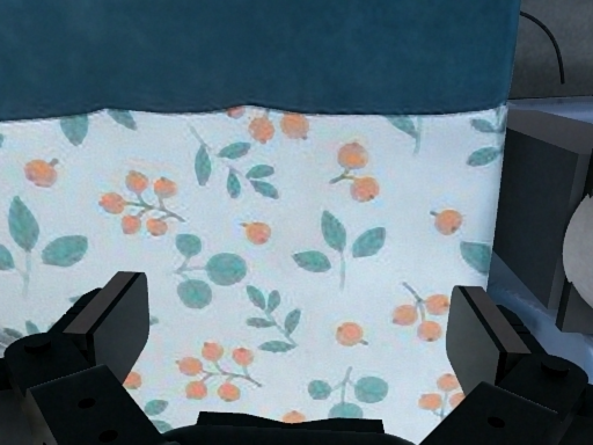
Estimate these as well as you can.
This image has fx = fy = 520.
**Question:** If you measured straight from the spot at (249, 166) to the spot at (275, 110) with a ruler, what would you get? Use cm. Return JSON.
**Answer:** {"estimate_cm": 5.1}

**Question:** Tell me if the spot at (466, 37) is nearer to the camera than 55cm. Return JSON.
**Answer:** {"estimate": true}

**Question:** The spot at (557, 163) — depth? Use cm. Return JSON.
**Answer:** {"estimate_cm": 46.2}

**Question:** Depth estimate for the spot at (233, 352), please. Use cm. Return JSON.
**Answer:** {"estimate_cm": 49.1}

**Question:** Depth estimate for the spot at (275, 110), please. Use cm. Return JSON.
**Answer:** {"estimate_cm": 42.2}

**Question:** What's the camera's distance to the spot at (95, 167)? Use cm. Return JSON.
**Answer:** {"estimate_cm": 44.2}

